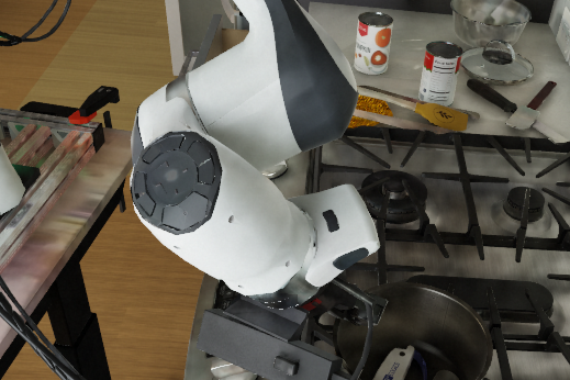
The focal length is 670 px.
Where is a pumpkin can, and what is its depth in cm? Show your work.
Position in the image: (380, 38)
Opposite edges: (370, 75), (376, 12)
Span in the image = √((376 - 370)² + (75 - 12)²) = 63 px
Physical span ≈ 13.2 cm
Distance = focal length × physical span / span in the image = 670 × 13.2 / 63 = 140.4 cm
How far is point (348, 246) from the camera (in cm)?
56.2
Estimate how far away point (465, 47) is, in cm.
163.4
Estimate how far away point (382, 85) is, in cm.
145.3
